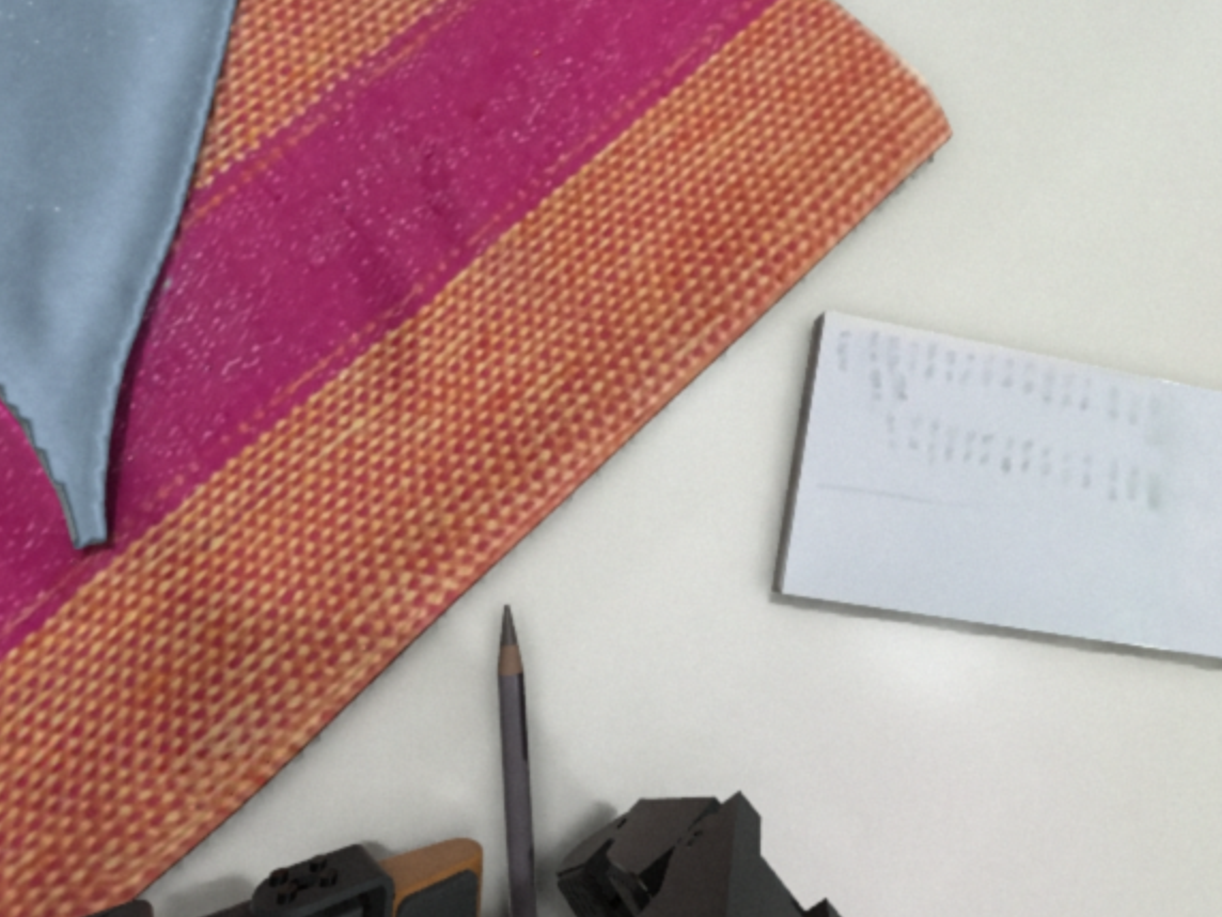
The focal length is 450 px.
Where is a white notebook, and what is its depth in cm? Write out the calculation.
Pixel: (904, 430)
Endpoints: (1019, 628), (1061, 359)
Span in pixels = sqrt((1061 - 1019)^2 + (628 - 359)^2) = 272 px
True span ≈ 10.0 cm
Depth = focal length * true span / span in pixels = 450 * 10.0 / 272 = 16.5 cm
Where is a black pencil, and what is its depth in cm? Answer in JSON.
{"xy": [513, 826], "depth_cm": 14.3}
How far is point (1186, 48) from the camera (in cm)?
19.2
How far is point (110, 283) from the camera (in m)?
0.150
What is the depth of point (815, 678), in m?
0.161
